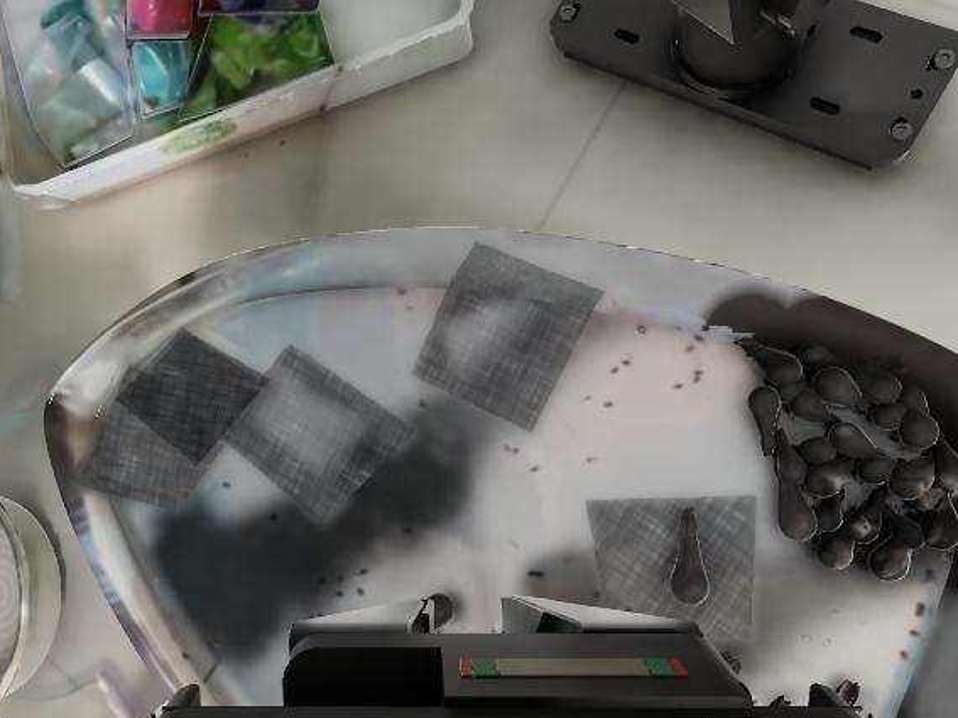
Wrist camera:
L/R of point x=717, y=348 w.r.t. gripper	right
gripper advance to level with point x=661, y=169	252 mm
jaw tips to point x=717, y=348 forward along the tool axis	65 mm
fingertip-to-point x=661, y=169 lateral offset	right: 124 mm
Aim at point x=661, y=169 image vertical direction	up
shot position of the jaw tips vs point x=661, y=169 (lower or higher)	lower
